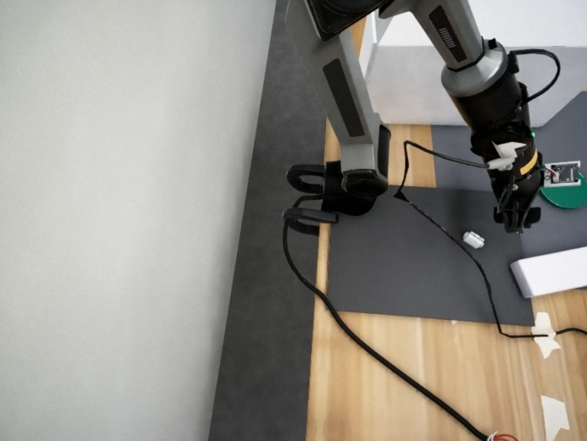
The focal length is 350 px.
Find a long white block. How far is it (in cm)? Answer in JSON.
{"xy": [565, 266], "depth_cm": 53.2}
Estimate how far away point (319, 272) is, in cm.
56.5
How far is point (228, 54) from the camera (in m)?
1.000
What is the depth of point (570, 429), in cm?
48.0
